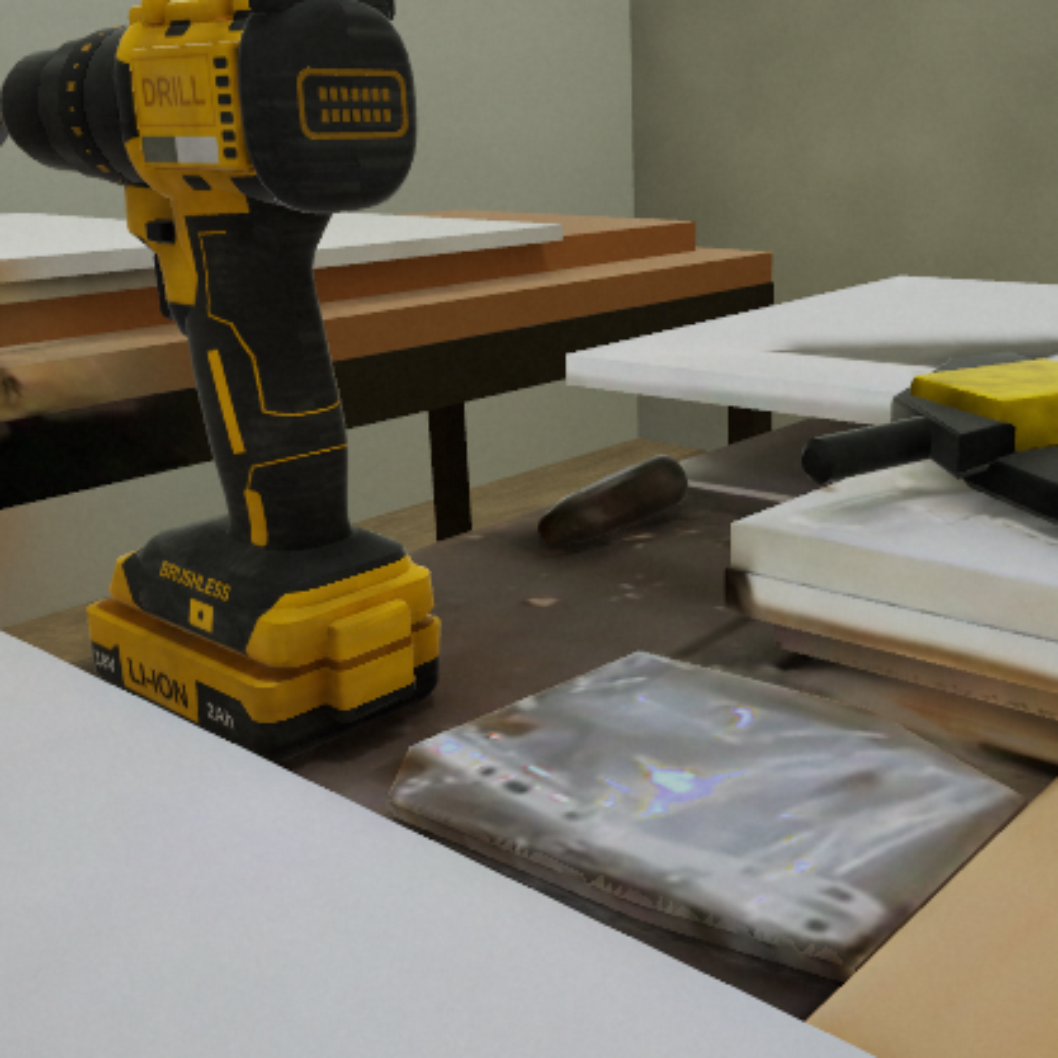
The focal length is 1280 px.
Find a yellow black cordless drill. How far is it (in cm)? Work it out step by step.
Position in the image: (280, 660)
Opposite edges: (136, 5), (371, 722)
Apparent size = sqrt((371 - 136)^2 + (722 - 5)^2) = 755 px
True size: about 22.4 cm
Distance from the camera = focal length * true size / apparent size = 1280 * 22.4 / 755 = 38.0 cm
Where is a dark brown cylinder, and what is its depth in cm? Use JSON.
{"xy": [559, 523], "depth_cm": 59.5}
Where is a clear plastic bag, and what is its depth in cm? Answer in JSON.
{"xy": [686, 805], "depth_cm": 36.3}
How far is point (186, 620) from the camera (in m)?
0.415
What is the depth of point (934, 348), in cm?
67.0
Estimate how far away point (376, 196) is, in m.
0.365
